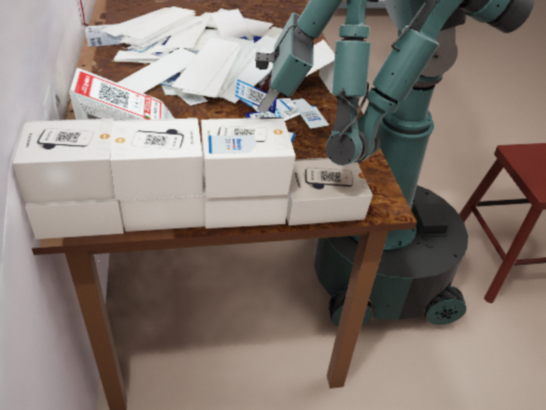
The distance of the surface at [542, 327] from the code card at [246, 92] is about 1.44 m.
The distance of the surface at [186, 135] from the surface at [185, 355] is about 0.93 m.
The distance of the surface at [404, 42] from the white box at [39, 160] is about 0.65 m.
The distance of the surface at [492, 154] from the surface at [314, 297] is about 1.29 m.
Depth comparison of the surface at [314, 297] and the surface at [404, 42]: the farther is the surface at [314, 297].
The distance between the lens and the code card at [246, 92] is 1.05 m.
